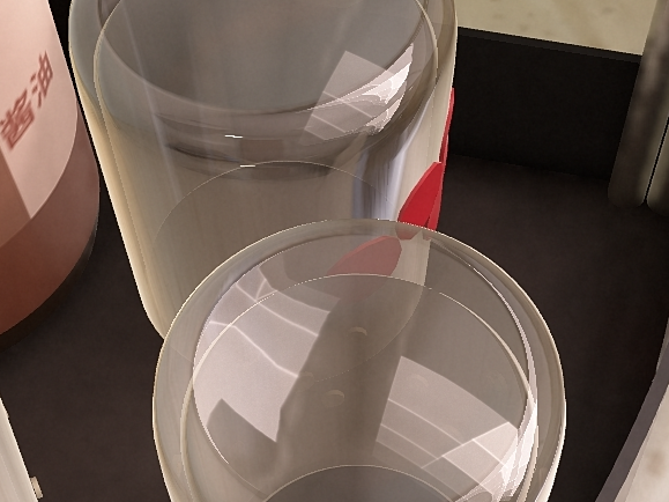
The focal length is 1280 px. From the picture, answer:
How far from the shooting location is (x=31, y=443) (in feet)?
0.677

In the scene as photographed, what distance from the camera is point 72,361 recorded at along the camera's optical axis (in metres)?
0.215

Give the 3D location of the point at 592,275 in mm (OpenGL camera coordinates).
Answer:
(45, -4, -224)

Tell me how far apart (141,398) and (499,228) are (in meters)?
0.070

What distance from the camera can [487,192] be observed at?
23.6cm

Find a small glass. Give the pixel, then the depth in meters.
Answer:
(385, 361), 0.144 meters

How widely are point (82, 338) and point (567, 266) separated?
3.35 inches

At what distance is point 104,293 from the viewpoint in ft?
0.734

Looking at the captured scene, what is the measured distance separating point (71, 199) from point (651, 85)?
0.311ft

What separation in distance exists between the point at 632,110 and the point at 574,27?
6.9 centimetres

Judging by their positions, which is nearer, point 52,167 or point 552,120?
point 52,167

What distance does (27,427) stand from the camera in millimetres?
208

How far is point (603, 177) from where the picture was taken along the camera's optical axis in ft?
0.777

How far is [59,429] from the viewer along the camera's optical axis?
208mm

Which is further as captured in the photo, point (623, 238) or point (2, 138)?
point (623, 238)

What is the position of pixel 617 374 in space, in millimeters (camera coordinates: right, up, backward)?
(47, -20, -213)

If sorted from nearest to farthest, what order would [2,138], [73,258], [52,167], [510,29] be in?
[2,138] < [52,167] < [73,258] < [510,29]

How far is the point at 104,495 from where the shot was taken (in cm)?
20.1
